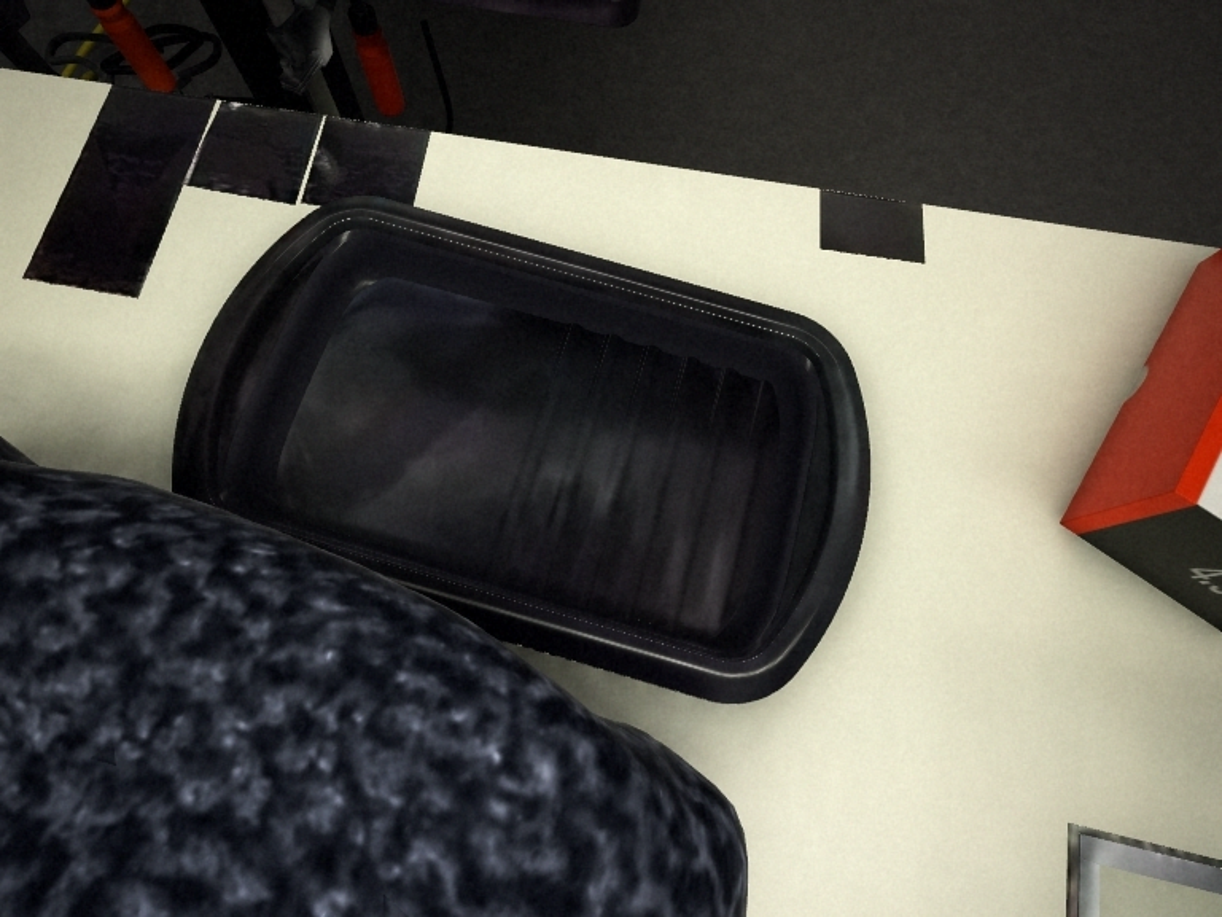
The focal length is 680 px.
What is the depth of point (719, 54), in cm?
133.5
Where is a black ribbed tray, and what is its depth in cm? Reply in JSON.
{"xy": [600, 462], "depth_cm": 27.8}
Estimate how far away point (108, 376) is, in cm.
28.0
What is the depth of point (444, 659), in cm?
15.2
